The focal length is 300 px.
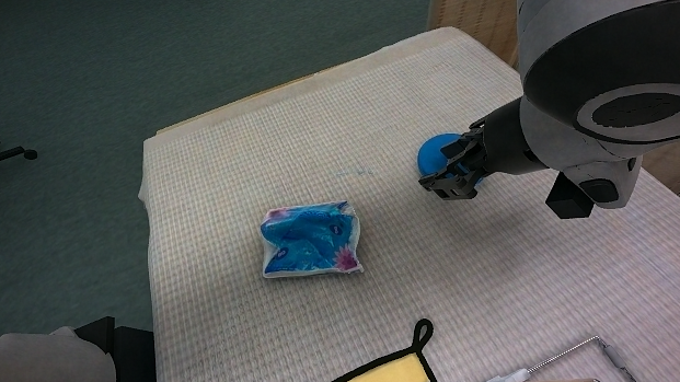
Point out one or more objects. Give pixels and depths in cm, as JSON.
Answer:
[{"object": "blue tissue pack", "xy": [286, 233], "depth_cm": 40.5}]

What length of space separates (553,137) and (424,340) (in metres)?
0.250

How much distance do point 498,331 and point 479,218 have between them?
144 mm

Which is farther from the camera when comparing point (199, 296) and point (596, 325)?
point (199, 296)

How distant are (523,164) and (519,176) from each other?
0.183 m

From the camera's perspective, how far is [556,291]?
361 millimetres

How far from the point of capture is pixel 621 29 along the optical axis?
125 millimetres

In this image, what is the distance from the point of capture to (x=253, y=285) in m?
0.408

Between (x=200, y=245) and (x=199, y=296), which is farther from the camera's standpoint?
(x=200, y=245)

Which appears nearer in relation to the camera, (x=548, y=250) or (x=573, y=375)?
(x=573, y=375)

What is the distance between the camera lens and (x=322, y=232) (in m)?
0.388

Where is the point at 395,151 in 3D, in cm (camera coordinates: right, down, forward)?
(9.2, -6.6, 49.8)

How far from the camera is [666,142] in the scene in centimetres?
20.7

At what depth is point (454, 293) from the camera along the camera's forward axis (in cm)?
37.3

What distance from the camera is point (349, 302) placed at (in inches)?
15.03

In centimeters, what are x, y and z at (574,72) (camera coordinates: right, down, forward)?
(11.0, -5.6, 14.3)

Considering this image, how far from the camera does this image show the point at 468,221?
42.0cm

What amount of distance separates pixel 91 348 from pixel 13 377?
98 millimetres
